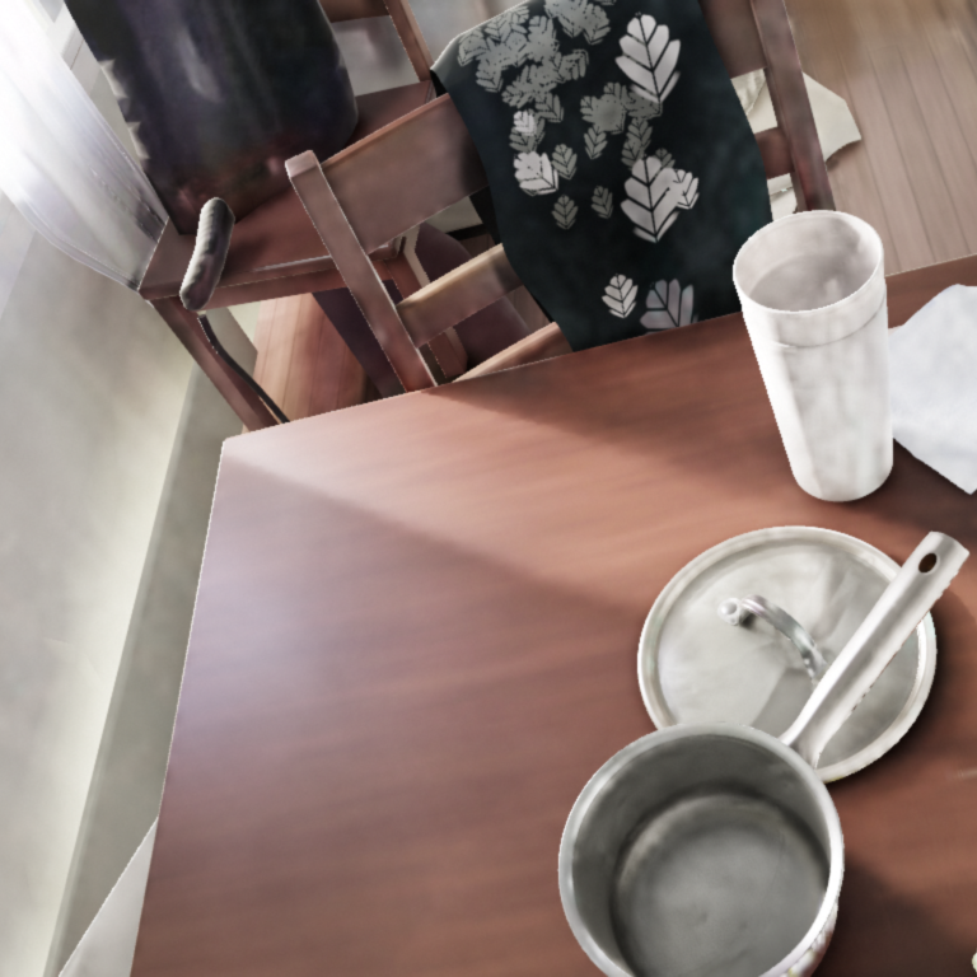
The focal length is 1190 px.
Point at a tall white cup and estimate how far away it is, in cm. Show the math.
Pixel: (846, 433)
Edges: (758, 360), (889, 351)
Span in the image = sqrt((889 - 758)^2 + (360 - 351)^2) = 131 px
Physical span: about 8.2 cm
Distance = focal length * physical span / span in the image = 1190 * 8.2 / 131 = 74.5 cm
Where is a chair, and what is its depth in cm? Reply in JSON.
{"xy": [225, 249], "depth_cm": 170.4}
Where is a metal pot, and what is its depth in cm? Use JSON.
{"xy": [730, 818], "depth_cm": 72.3}
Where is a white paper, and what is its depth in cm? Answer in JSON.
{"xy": [948, 417], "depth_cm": 85.3}
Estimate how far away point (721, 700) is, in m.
0.768
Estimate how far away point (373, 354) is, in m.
2.047
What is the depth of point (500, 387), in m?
1.012
